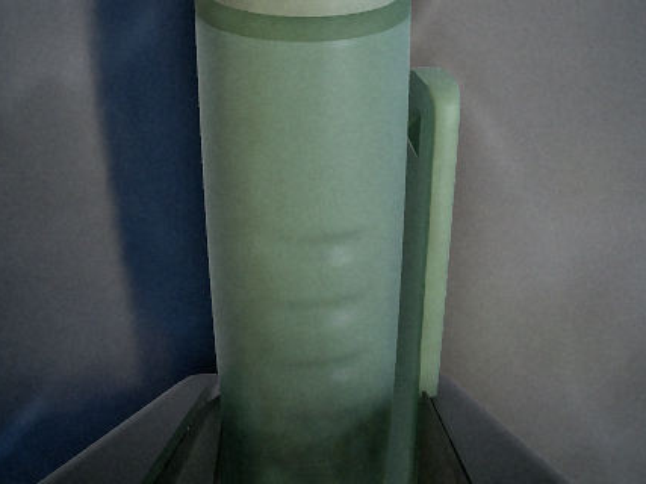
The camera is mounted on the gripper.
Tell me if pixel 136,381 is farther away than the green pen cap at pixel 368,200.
yes
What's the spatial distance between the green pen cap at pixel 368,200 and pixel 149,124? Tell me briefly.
They're about 2.2 cm apart.
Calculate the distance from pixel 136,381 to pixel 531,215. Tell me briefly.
Approximately 3.8 cm.
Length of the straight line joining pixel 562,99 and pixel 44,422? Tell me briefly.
The distance is about 5.4 cm.
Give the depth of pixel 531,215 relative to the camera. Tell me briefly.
7.4 cm from the camera.
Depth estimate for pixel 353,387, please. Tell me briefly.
It's roughly 6.4 cm from the lens.
